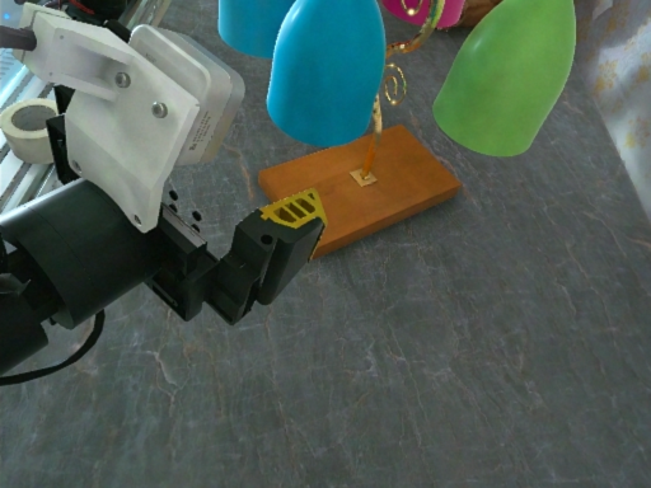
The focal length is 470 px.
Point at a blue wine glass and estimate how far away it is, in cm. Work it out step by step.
Position in the image: (317, 95)
Opposite edges: (273, 62), (381, 78)
Span in pixels = √((381 - 273)² + (78 - 62)²) = 109 px
Physical span ≈ 7.4 cm
Distance = focal length × physical span / span in pixels = 470 × 7.4 / 109 = 31.9 cm
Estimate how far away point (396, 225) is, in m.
0.533
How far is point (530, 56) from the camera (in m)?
0.296
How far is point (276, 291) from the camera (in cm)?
25.4
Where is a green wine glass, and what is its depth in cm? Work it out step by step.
Position in the image: (497, 116)
Opposite edges: (463, 45), (560, 94)
Span in pixels = √((560 - 463)² + (94 - 45)²) = 109 px
Physical span ≈ 7.5 cm
Distance = focal length × physical span / span in pixels = 470 × 7.5 / 109 = 32.3 cm
